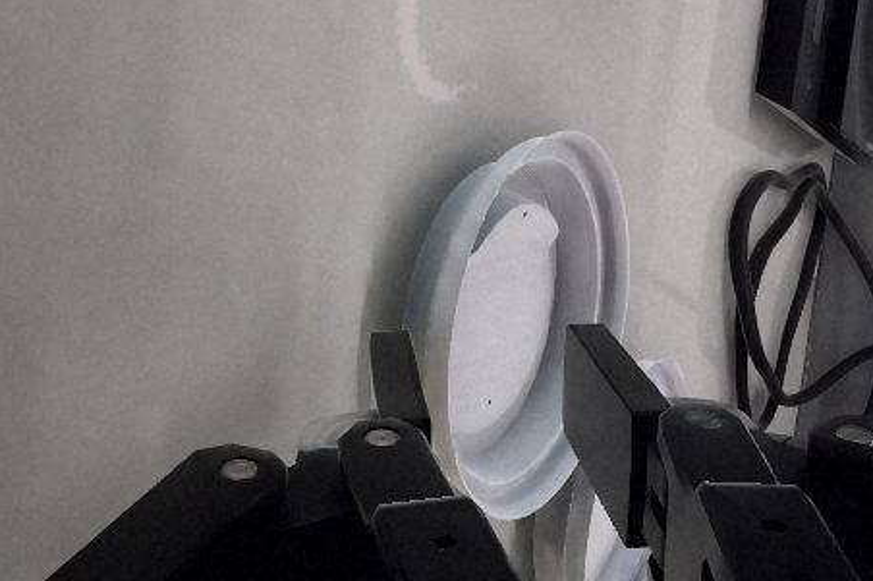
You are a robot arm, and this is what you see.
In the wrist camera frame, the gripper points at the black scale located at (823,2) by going up.
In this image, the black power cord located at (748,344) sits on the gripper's right.
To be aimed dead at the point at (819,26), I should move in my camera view up.
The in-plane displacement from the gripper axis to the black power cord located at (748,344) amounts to 6.1 inches to the right and 3.5 inches down.
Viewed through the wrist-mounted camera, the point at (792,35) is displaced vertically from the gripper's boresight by 1.7 inches up.
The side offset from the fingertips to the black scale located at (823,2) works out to 7.5 inches to the right.
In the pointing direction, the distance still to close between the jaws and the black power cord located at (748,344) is 8.5 inches.
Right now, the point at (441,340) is 0.8 inches from the gripper tips.
